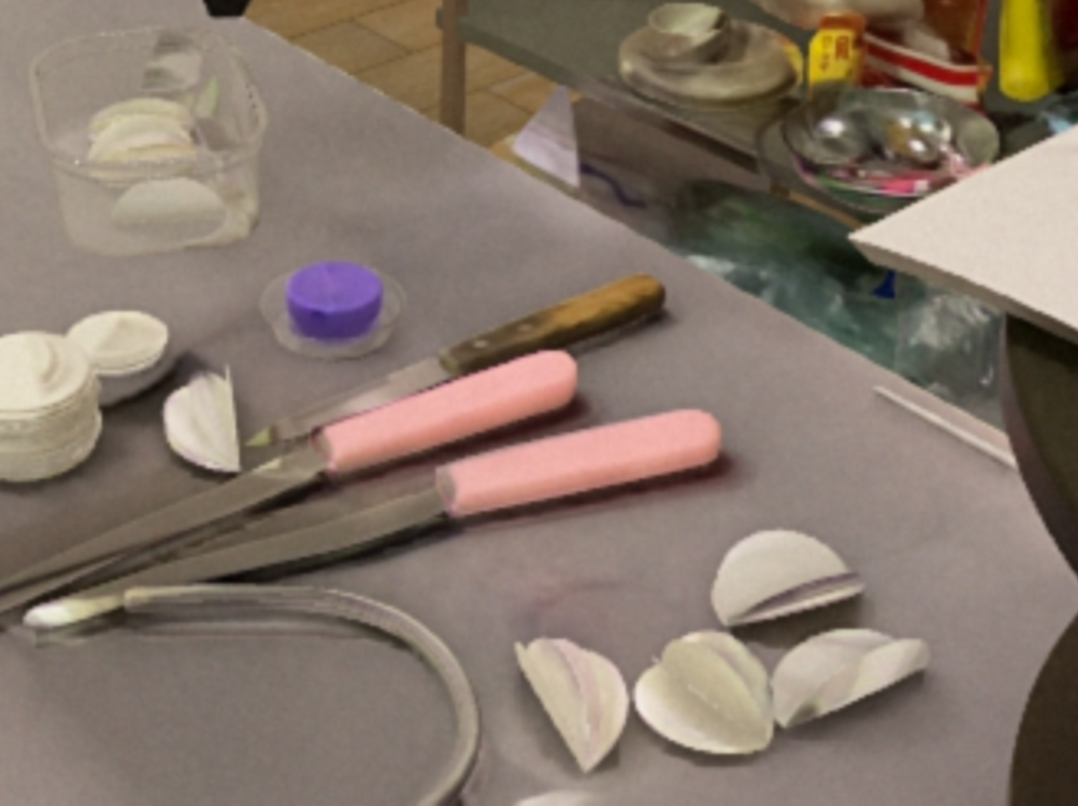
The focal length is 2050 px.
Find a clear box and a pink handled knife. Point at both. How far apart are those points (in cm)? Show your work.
Clear box: pixel (158, 208), depth ≈ 88.7 cm
Pink handled knife: pixel (558, 381), depth ≈ 79.0 cm
Gap across the image ≈ 18.2 cm
Depth gap = 88.7 - 79.0 = 9.7 cm
Total distance = √(gap across the image² + depth gap²) = √(18.2² + 9.7²) = 20.6 cm
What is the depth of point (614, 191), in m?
2.065
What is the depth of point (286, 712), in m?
0.655
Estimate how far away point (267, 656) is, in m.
0.678
